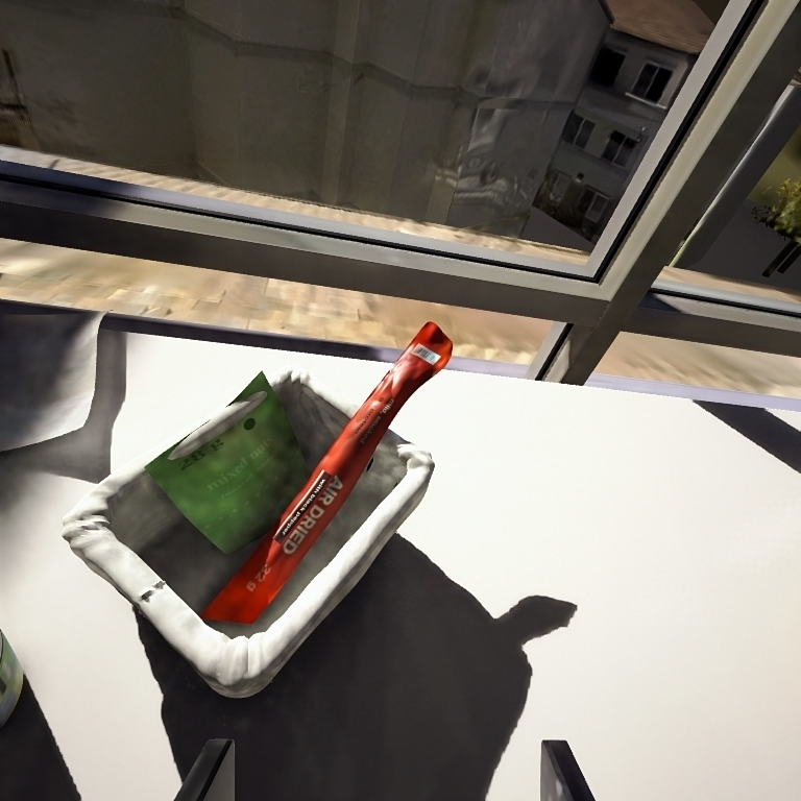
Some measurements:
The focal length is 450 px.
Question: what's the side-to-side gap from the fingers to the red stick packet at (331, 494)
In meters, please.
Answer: I'd say 0.044 meters to the left.

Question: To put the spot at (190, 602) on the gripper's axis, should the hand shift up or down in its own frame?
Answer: It's down in the gripper's frame.

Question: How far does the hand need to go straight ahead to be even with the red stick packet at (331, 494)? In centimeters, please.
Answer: 17.3 centimeters more.

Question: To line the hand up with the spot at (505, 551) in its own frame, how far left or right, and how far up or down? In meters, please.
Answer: It's 0.092 meters to the right and 0.027 meters down.

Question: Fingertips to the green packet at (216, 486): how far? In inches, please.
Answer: roughly 8.1 inches

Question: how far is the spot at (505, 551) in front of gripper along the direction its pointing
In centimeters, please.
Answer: Roughly 24.5 centimeters.

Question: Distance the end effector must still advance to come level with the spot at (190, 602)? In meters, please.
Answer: Estimated 0.155 meters.

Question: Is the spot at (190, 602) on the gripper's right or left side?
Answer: Left, no doubt.

